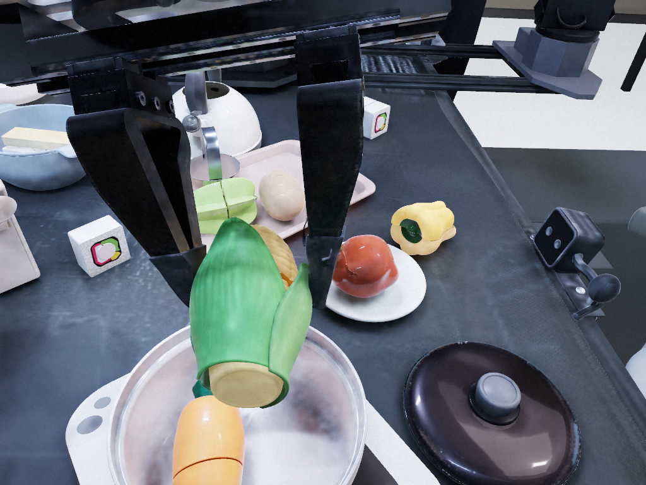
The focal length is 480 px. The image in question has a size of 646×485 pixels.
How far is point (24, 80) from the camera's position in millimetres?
162

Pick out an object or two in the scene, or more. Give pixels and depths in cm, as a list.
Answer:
- corn (240, 361): 14.6 cm
- white sushi slice (99, 248): 39.8 cm
- yellow-orange toy (416, 223): 42.8 cm
- dark pot lid (475, 424): 30.3 cm
- red toy fruit (363, 276): 36.6 cm

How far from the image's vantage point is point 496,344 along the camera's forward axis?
37.3cm

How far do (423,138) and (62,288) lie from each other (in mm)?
461

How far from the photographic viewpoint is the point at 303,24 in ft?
0.484

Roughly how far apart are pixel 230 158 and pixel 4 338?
25.9 centimetres

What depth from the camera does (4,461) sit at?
28.4cm

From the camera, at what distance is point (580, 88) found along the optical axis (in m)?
0.739

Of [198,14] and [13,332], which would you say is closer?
[198,14]

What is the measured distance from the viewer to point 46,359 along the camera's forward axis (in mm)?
341

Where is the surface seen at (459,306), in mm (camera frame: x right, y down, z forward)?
(114, 54, 402)

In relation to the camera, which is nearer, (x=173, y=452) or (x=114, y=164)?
(x=114, y=164)

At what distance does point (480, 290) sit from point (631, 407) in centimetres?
13.5

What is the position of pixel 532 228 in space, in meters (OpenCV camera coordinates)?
(0.216, -0.015, 0.497)

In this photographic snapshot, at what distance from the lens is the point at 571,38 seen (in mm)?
741

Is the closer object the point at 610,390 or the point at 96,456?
the point at 96,456

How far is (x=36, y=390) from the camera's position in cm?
32.1

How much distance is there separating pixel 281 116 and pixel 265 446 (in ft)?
1.645
